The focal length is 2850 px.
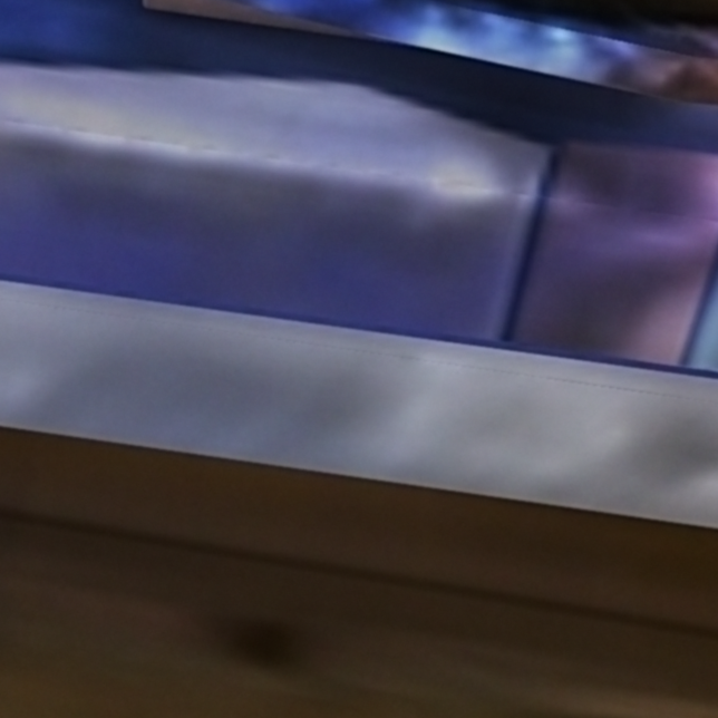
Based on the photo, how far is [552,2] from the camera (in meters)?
0.480

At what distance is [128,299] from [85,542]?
139 mm

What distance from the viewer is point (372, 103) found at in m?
0.509

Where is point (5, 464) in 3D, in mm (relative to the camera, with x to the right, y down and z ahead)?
(-85, 25, 685)

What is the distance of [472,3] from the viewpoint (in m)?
0.479

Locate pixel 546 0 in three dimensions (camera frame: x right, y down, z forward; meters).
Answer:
(0.032, -0.061, 0.480)

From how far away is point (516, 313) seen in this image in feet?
1.725

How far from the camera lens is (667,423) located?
1.852ft

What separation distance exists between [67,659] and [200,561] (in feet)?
0.137

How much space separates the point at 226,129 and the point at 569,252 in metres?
0.065

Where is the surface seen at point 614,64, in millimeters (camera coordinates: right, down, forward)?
(43, -50, 482)

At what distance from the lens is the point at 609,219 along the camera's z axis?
19.83 inches

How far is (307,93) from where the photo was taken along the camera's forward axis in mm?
509

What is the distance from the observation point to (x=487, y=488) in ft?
1.926

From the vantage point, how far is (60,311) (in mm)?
554
